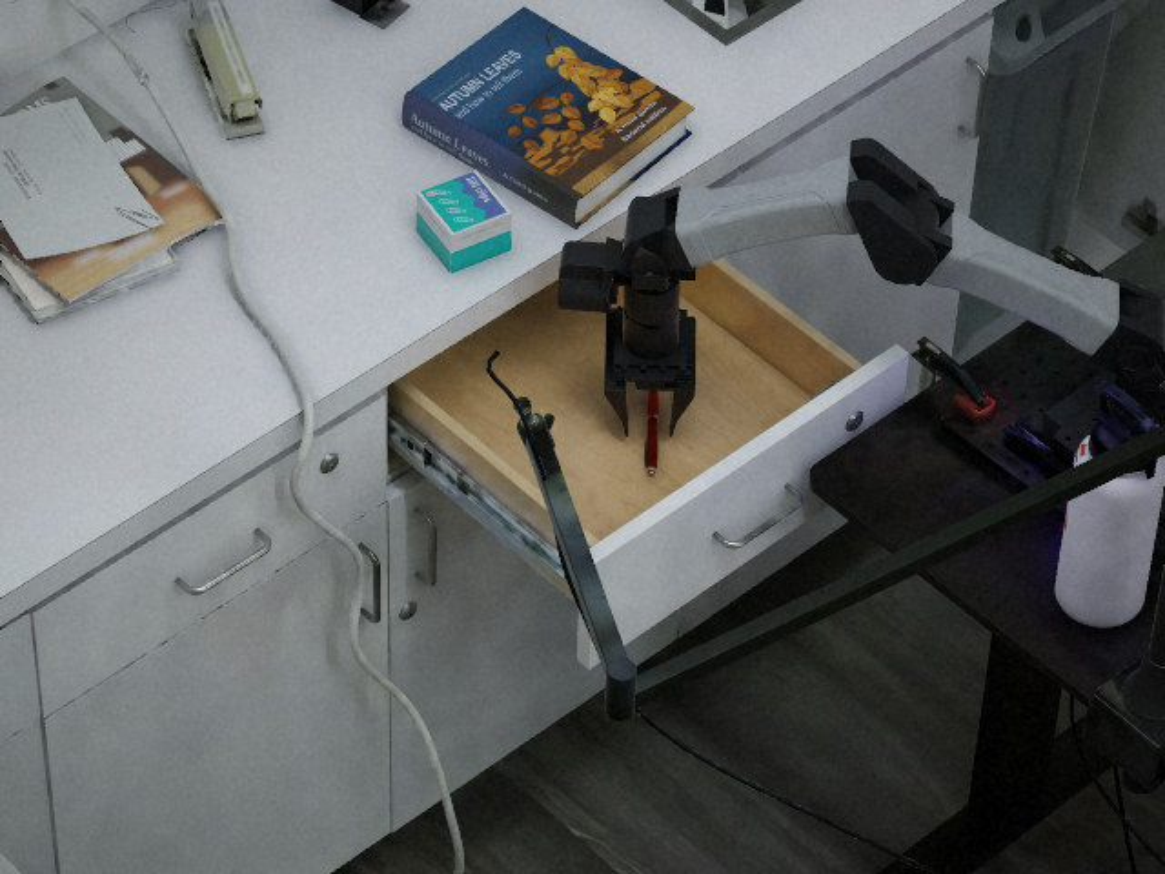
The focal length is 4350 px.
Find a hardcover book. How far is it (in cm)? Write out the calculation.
Pixel: (603, 111)
Opposite edges: (451, 59), (644, 173)
Apparent size = √((644 − 451)² + (173 − 59)²) = 224 px
Real size ≈ 24.4 cm
Depth = focal length × real size / apparent size = 4350 × 24.4 / 224 = 473.8 cm
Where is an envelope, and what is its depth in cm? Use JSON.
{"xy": [64, 208], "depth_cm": 445.6}
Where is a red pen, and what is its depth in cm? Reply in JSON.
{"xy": [652, 465], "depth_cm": 446.6}
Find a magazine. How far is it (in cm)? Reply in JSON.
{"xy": [199, 213], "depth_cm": 447.1}
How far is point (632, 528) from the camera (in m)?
4.279
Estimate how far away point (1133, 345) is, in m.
4.327
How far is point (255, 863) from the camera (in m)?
4.738
